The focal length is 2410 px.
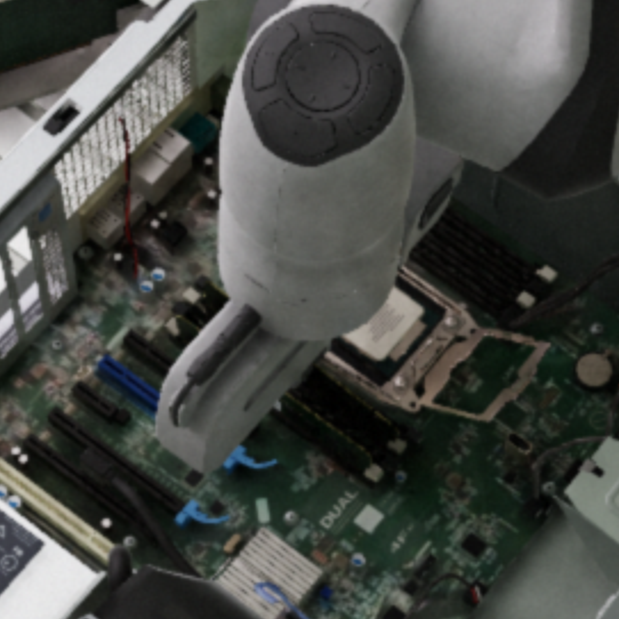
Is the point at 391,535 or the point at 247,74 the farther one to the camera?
the point at 391,535

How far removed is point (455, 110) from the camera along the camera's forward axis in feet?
3.584

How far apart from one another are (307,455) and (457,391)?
0.091 m

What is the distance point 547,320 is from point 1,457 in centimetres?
31.0

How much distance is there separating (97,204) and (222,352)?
221 mm

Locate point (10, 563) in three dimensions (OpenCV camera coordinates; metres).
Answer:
(-0.139, 0.118, 1.124)

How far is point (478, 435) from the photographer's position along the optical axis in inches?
51.63

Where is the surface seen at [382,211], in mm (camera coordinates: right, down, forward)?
(32, -43, 1070)

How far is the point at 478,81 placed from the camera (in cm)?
108.2

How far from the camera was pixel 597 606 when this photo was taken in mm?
1284

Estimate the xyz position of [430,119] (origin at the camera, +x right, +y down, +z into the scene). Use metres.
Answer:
(0.055, -0.086, 1.103)

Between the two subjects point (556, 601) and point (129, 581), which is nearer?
point (129, 581)

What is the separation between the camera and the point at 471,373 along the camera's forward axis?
1.327 meters

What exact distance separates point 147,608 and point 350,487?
0.198 m

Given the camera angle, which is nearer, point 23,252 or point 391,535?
point 391,535

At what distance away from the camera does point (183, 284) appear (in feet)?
4.429

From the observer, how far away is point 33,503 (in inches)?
50.41

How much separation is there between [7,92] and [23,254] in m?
0.104

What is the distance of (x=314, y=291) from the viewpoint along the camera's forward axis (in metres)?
1.120

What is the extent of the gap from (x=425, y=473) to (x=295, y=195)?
302 mm

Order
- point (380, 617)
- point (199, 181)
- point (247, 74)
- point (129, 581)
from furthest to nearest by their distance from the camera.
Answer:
point (199, 181) → point (380, 617) → point (129, 581) → point (247, 74)

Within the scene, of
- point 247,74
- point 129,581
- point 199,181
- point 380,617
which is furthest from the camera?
point 199,181

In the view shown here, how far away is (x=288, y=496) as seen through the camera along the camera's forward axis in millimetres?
1295
